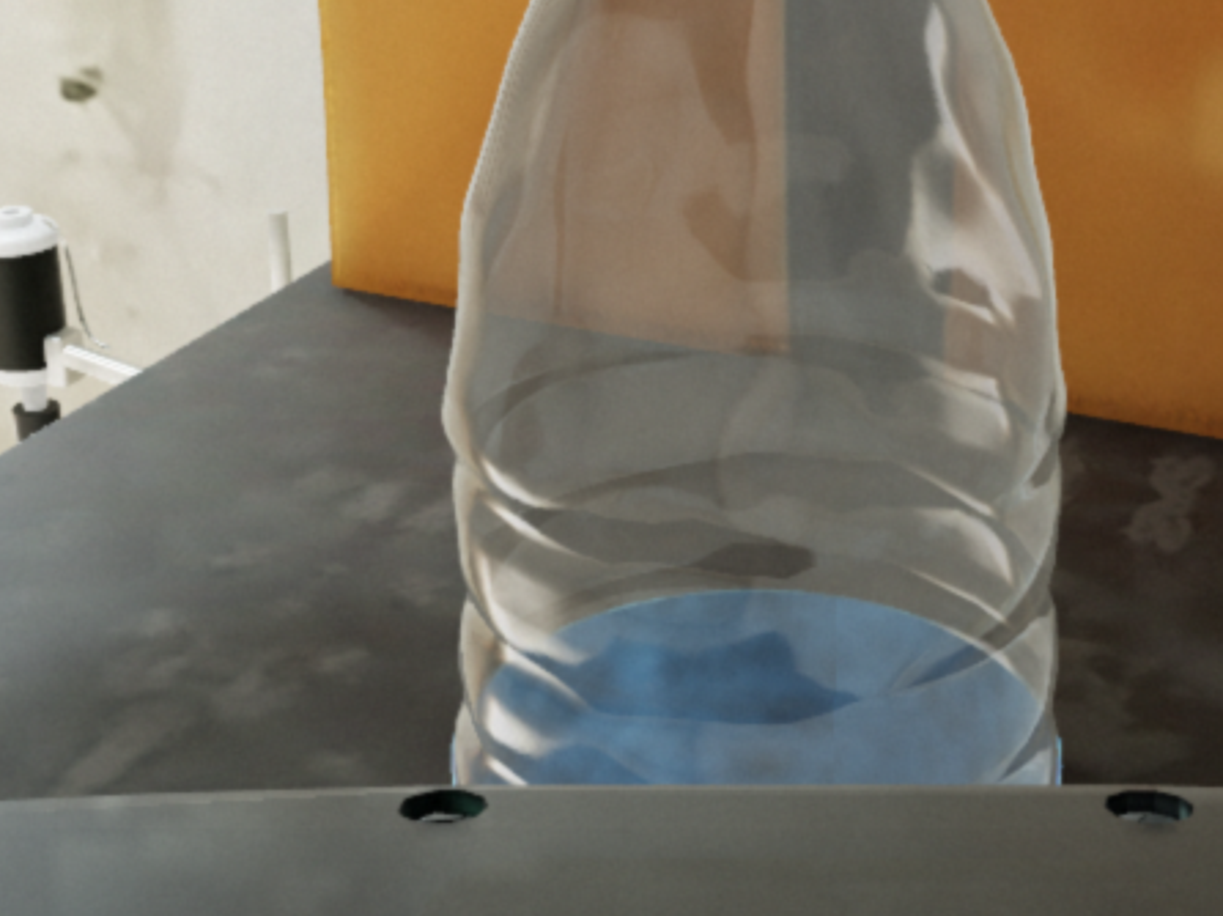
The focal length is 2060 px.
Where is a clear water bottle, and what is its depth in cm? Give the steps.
Location: (675, 467)
Endpoints: (469, 190), (1039, 190)
Size in the image = 1039 − 469 = 570 px
Actual size ≈ 5.2 cm
Distance from the camera = focal length × actual size ÷ size in the image = 2060 × 5.2 ÷ 570 = 18.8 cm
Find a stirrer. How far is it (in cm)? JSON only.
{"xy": [12, 294], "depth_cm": 127.3}
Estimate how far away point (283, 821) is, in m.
0.069
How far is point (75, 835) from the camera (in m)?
0.068
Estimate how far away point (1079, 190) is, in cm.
53.9
